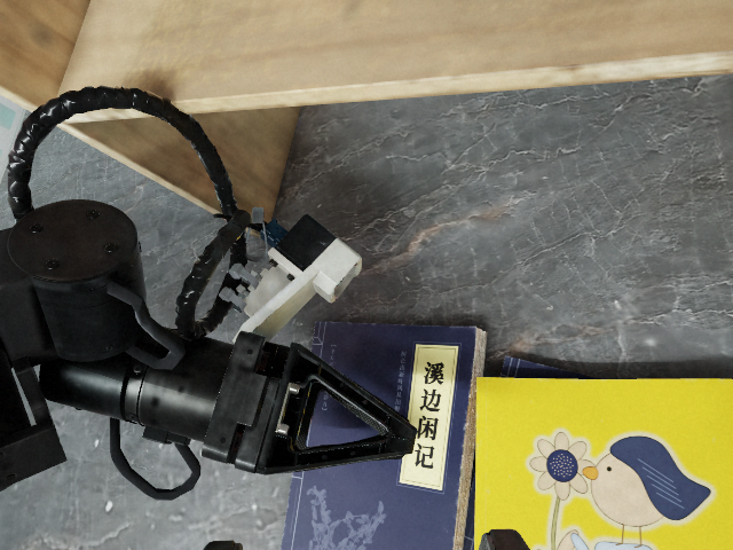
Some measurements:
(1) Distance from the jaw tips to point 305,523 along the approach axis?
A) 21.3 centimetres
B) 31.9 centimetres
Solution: A
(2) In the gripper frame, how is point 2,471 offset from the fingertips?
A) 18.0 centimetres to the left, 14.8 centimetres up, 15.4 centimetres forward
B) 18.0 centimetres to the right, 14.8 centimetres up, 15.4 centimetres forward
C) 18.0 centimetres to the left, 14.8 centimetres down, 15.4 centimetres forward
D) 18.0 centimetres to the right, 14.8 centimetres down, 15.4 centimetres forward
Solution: C
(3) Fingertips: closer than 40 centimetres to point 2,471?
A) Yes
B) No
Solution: A
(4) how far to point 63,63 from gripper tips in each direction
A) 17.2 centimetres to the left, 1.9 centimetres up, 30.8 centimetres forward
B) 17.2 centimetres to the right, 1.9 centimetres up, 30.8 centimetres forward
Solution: A
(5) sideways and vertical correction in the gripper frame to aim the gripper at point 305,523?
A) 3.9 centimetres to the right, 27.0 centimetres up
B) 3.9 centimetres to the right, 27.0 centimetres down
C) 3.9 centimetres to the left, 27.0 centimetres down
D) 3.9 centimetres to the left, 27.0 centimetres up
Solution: C
